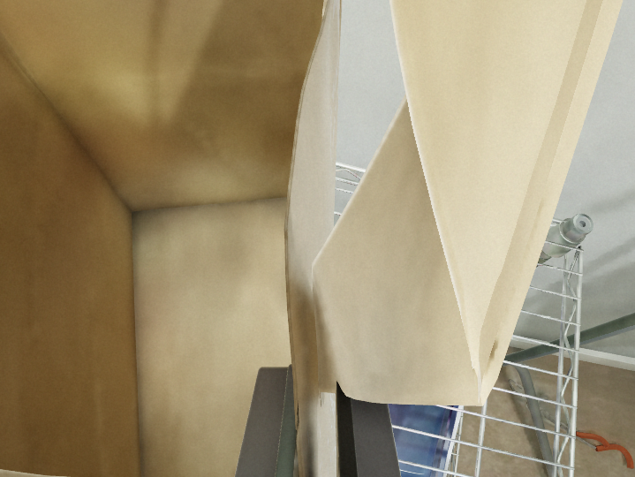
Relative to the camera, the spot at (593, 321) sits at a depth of 116 centimeters.
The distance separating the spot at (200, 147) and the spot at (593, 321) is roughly 119 centimeters.
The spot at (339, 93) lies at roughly 61 centimeters from the camera.
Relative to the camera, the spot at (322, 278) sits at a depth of 6 centimeters.
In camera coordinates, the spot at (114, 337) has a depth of 35 centimeters.
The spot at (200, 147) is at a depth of 37 centimeters.
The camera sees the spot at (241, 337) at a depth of 40 centimeters.
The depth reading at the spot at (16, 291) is 24 centimeters.
